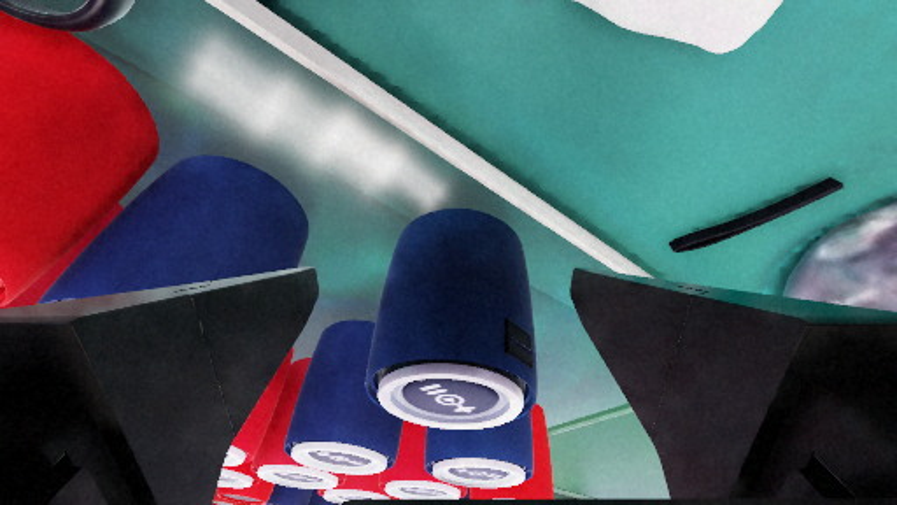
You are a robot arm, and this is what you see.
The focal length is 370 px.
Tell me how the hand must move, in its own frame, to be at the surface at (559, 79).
right: 5.8 cm; up: 6.3 cm; forward: 9.8 cm
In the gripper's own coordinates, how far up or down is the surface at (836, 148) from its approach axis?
up: 2.8 cm
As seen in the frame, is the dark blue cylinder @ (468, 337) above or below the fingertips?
below
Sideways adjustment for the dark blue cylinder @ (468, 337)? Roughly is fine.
right: 1 centimeter
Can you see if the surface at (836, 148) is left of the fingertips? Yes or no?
no
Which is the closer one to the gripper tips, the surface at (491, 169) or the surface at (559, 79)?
the surface at (491, 169)
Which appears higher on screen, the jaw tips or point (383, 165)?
point (383, 165)
